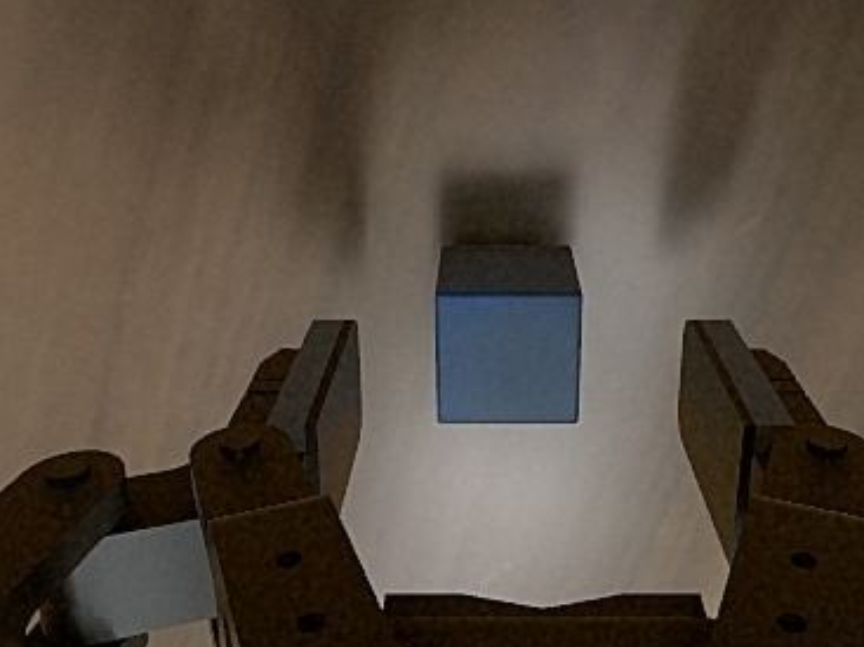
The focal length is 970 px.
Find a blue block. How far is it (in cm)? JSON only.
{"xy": [486, 379], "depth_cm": 17.0}
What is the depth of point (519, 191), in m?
0.185
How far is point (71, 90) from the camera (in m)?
0.178
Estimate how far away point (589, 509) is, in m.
0.208
